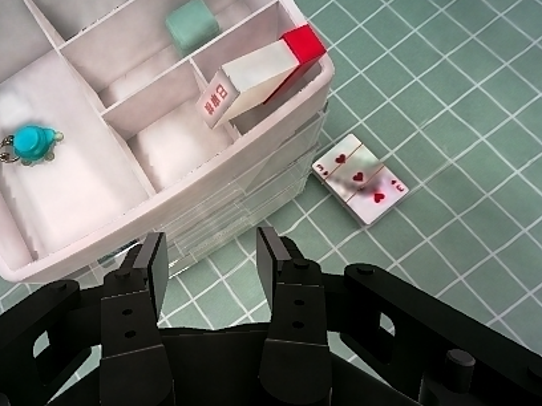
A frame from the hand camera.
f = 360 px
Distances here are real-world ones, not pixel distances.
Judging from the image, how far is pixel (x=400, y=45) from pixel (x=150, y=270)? 42.7 centimeters
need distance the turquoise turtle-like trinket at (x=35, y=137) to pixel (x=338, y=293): 20.4 centimeters
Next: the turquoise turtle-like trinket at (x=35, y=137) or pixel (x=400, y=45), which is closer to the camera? the turquoise turtle-like trinket at (x=35, y=137)
